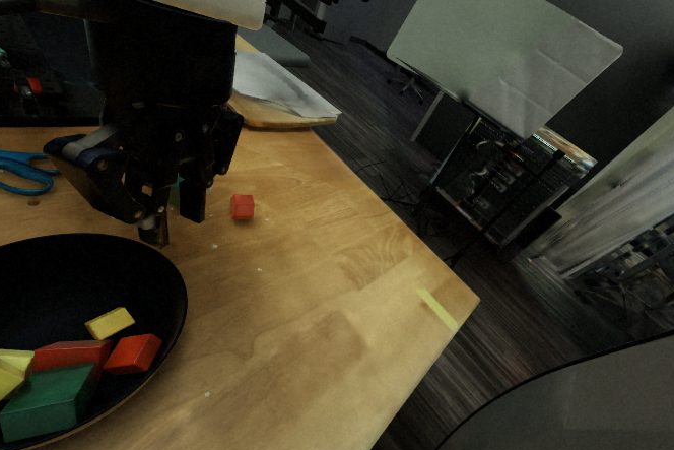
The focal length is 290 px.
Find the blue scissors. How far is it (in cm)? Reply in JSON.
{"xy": [3, 158], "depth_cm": 35.3}
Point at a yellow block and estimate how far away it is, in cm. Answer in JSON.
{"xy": [123, 318], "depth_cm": 28.0}
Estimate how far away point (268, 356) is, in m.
0.33
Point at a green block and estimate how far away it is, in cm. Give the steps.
Pixel: (55, 410)
Opposite edges: (42, 369), (56, 430)
Apparent size = sqrt((56 - 42)^2 + (430 - 369)^2) = 63 px
True size: about 4.8 cm
Depth = focal length * true size / apparent size = 290 * 4.8 / 63 = 22.1 cm
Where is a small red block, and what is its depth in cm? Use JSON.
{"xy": [140, 350], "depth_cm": 25.5}
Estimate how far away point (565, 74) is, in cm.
92.0
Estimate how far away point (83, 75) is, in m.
0.53
